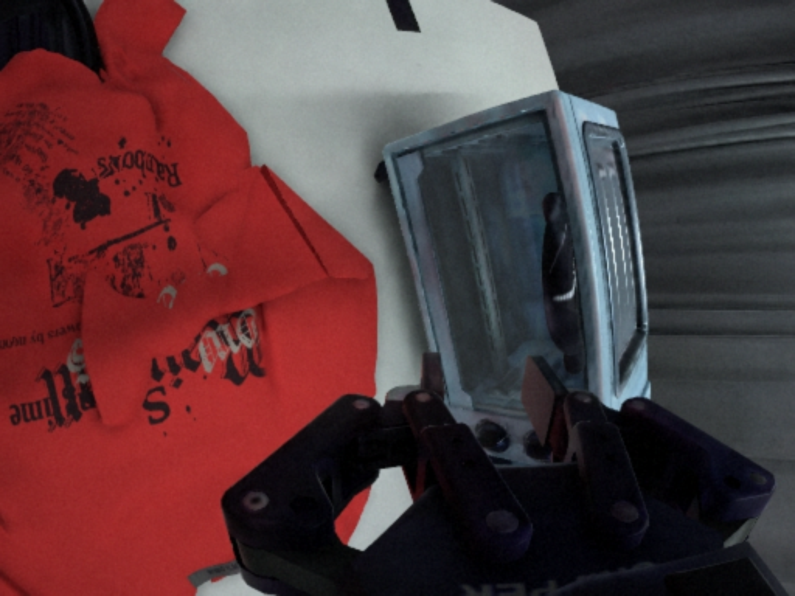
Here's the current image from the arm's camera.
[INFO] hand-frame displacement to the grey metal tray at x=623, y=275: right by 177mm / up by 3mm / forward by 204mm
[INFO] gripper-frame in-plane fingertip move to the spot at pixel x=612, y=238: right by 150mm / up by 40mm
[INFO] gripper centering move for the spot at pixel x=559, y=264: right by 67mm / up by 30mm
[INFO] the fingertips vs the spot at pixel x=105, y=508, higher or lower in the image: higher
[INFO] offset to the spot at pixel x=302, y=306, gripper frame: left by 115mm / down by 14mm / forward by 146mm
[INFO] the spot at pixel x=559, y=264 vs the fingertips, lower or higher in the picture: higher
